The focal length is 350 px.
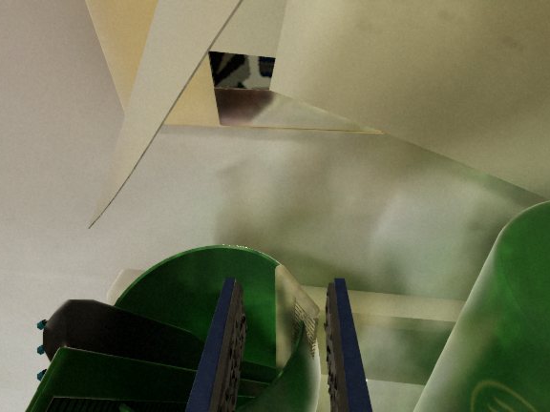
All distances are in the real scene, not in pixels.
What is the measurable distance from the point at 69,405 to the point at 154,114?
0.319 ft

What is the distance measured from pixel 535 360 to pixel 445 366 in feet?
0.24

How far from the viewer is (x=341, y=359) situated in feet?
0.33

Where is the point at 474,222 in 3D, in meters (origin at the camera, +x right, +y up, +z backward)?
(0.123, -0.010, -0.210)

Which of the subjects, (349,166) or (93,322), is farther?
(349,166)

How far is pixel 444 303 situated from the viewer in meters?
0.26

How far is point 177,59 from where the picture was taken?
70 millimetres

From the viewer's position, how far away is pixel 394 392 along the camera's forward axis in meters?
0.27

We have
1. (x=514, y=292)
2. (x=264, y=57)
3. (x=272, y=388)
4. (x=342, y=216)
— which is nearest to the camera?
(x=514, y=292)

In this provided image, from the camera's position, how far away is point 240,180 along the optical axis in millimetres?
222

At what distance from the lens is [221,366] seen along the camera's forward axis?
3.94 inches

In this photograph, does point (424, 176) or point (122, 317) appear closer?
point (122, 317)

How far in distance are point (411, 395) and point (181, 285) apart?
199 mm

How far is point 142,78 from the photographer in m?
0.09

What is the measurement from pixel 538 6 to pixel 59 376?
19.7 centimetres

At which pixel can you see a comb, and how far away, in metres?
(292, 294), 0.150 metres

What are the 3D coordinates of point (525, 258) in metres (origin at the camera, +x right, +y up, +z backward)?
(0.085, -0.018, -0.115)

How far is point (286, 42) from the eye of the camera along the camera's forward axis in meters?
0.14
